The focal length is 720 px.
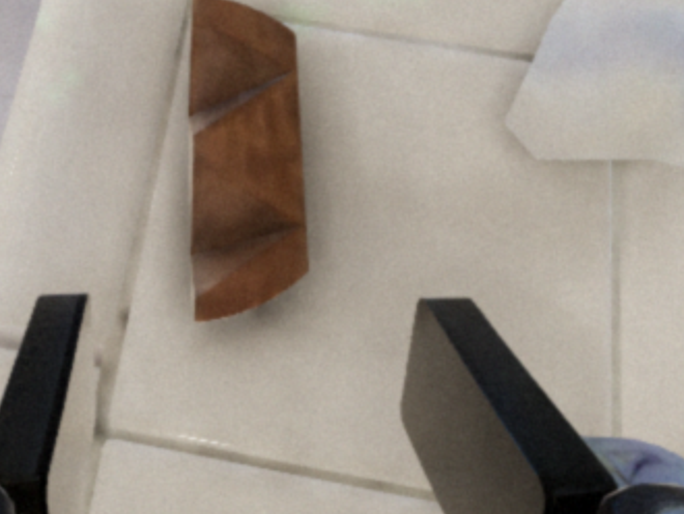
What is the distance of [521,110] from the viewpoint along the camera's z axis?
0.618 feet

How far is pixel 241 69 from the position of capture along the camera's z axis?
16.3 cm

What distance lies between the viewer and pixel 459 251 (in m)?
0.182

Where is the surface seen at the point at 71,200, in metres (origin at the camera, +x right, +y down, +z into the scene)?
(-0.064, -0.014, 0.162)

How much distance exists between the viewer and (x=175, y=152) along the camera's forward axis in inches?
6.81

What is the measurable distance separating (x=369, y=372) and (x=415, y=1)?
0.099 m

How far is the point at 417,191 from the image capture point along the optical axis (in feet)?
0.603

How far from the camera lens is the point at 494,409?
8.3 centimetres

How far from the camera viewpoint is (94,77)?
17.1 cm

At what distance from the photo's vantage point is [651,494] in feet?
0.233

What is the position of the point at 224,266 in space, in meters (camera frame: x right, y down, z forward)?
(-0.025, 0.002, 0.149)

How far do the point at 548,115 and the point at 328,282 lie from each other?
0.068 m

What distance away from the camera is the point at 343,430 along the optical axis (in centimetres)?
16.4

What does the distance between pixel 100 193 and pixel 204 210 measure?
1.14 inches

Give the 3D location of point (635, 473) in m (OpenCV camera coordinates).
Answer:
(0.028, 0.021, 0.081)
